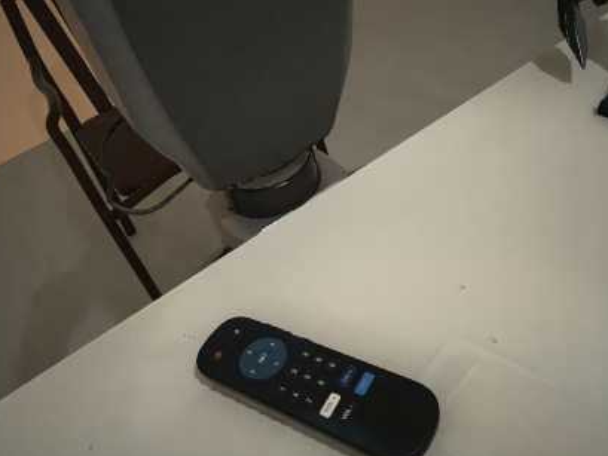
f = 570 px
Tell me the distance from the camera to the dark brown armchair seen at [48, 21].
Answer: about 1.43m
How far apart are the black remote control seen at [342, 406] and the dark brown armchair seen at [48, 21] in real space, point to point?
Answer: about 1.46m
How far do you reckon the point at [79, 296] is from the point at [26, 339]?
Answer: about 0.18m
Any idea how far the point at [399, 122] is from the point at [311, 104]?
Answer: about 1.54m
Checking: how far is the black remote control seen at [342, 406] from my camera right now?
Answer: about 0.28m
